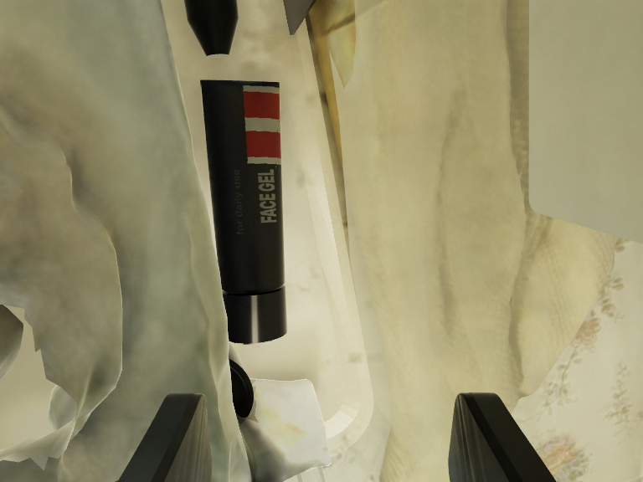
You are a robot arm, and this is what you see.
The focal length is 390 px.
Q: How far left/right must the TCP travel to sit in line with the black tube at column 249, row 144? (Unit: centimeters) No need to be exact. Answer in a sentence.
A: The horizontal offset in the image from the tool tip to the black tube at column 249, row 144 is 4 cm left.
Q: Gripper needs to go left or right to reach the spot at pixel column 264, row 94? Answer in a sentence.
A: To grasp the spot at pixel column 264, row 94, the jaws have to slide left.
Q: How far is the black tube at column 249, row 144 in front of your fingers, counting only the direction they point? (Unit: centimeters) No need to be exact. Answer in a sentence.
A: The fingertips would draw level with the black tube at column 249, row 144 after a forward move of 12 cm.
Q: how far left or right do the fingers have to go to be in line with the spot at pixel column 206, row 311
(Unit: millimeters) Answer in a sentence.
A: Lining my fingers up with the spot at pixel column 206, row 311 takes a sideways move of 38 mm left.
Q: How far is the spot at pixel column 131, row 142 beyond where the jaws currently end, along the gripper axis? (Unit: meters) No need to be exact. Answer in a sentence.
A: Ignoring sideways offset, the spot at pixel column 131, row 142 is ahead of the fingertips along the approach axis by 0.04 m.
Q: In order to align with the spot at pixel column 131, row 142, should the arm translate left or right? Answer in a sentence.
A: To line up with the spot at pixel column 131, row 142, the gripper must shift left.
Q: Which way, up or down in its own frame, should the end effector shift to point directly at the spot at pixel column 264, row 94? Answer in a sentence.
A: To aim directly at the spot at pixel column 264, row 94, the end effector must shift, in its own frame, up.
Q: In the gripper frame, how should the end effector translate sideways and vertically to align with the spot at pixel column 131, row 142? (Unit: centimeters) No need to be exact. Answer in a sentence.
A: The in-plane displacement from the gripper axis to the spot at pixel column 131, row 142 amounts to 5 cm left and 5 cm up.
